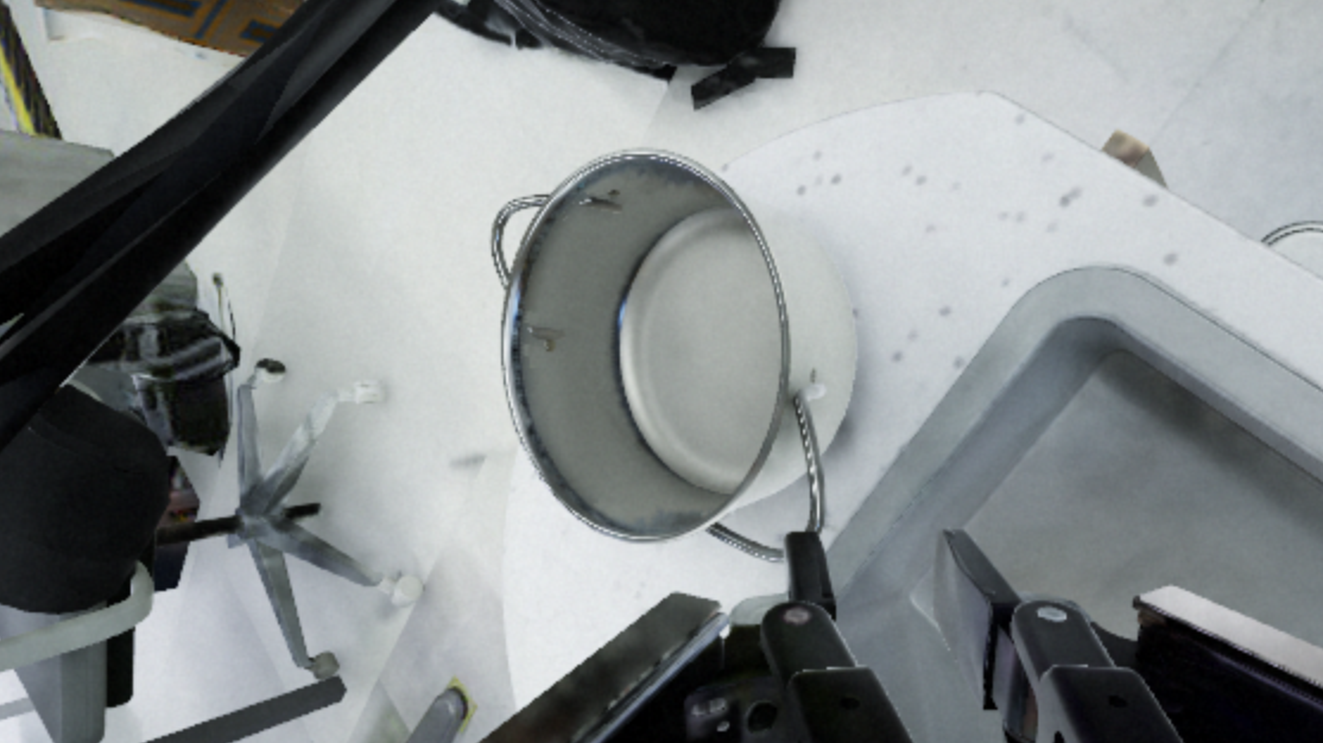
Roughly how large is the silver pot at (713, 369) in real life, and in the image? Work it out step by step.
Physical size ≈ 12.7 cm
Edge pixels: (639, 543), (693, 159)
Size in the image = √((693 − 639)² + (543 − 159)²) = 388 px
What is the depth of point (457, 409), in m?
1.352
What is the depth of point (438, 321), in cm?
136.2
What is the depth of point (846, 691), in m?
0.092
